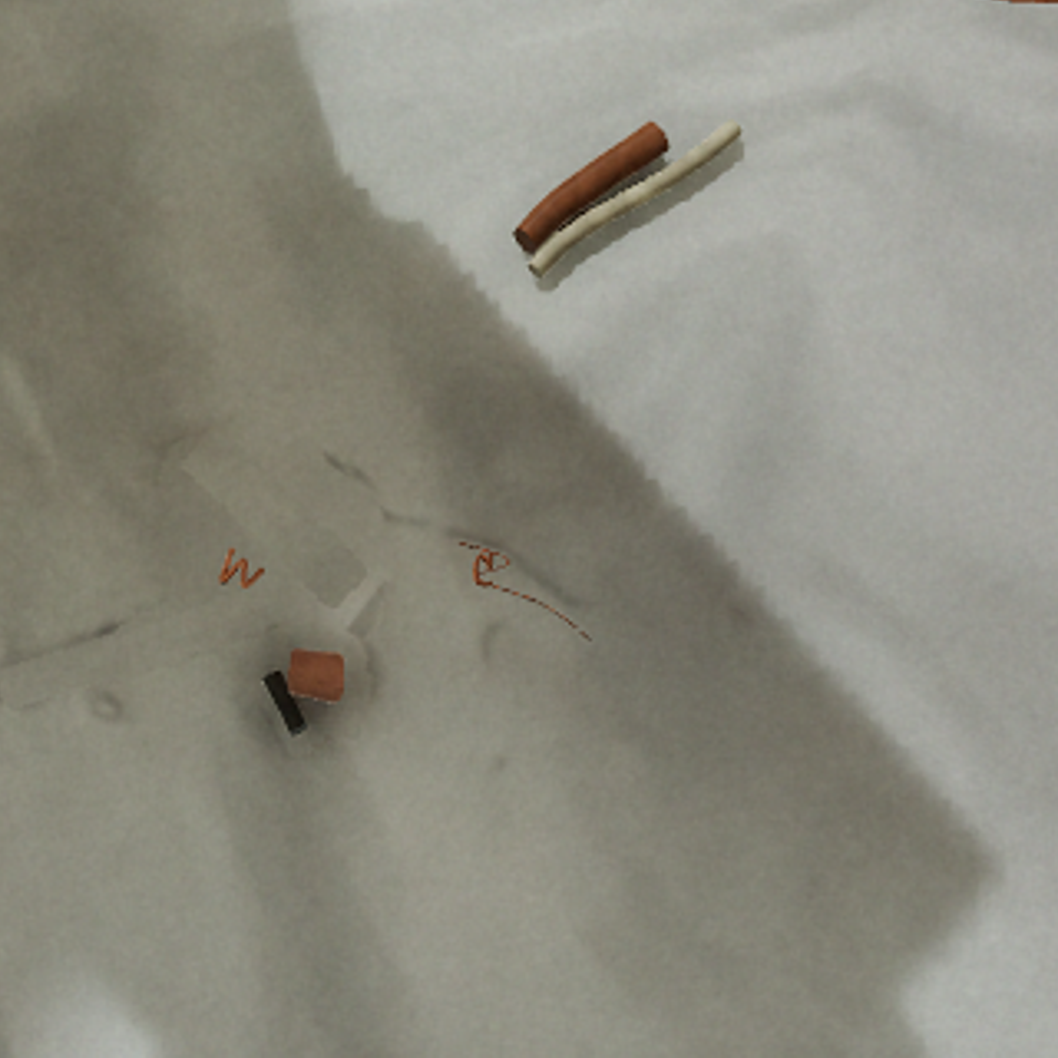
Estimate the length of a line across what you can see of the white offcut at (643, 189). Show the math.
True size ≈ 3.4 cm
Edge pixels: (529, 267), (739, 125)
Size in the image = √((739 − 529)² + (267 − 125)²) = 254 px
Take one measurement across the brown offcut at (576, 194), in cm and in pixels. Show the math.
True size ≈ 2.4 cm
Edge pixels: (515, 242), (663, 129)
Size in the image = √((663 − 515)² + (242 − 129)²) = 186 px
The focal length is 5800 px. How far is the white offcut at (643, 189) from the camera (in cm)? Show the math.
Depth = focal length × true size / size in the image = 5800 × 3.4 / 254 = 77.6 cm
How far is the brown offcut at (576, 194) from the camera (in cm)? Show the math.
Depth = focal length × true size / size in the image = 5800 × 2.4 / 186 = 74.8 cm
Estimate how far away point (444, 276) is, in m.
0.748
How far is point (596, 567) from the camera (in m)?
0.732
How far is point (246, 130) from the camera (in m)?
0.756
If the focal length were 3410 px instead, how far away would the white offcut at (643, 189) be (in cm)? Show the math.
Depth = focal length × true size / size in the image = 3410 × 3.4 / 254 = 45.6 cm
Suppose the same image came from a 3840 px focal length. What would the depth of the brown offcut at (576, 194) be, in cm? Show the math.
Depth = focal length × true size / size in the image = 3840 × 2.4 / 186 = 49.5 cm
